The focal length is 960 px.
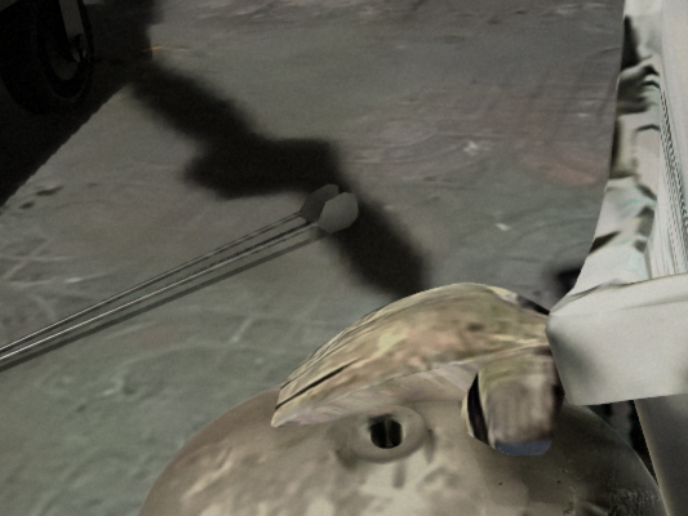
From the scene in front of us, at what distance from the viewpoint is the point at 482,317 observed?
1.656 ft

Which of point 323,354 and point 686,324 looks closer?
point 686,324

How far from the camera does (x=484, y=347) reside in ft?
1.57

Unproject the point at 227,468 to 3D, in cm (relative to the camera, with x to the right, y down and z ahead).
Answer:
(-6.1, 11.1, 50.3)

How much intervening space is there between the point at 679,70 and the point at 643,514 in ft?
0.77

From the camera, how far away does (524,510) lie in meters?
0.44

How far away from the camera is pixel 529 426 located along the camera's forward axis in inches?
16.36

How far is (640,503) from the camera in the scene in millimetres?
469

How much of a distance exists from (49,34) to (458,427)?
2.659 feet

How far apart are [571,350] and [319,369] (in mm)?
297

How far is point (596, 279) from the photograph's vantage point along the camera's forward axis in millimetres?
277

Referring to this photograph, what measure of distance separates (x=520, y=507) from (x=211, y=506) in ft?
0.51

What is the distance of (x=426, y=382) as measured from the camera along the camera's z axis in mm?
477

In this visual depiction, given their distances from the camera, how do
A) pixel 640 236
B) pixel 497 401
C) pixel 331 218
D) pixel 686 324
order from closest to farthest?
pixel 686 324 → pixel 640 236 → pixel 497 401 → pixel 331 218

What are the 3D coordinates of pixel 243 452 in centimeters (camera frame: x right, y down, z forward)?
(-5.4, 10.4, 51.0)

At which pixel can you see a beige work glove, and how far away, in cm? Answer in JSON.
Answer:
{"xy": [502, 330], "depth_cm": 49.4}

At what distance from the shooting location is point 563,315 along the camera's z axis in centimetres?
22.5

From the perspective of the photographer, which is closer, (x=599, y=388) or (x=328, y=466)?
(x=599, y=388)
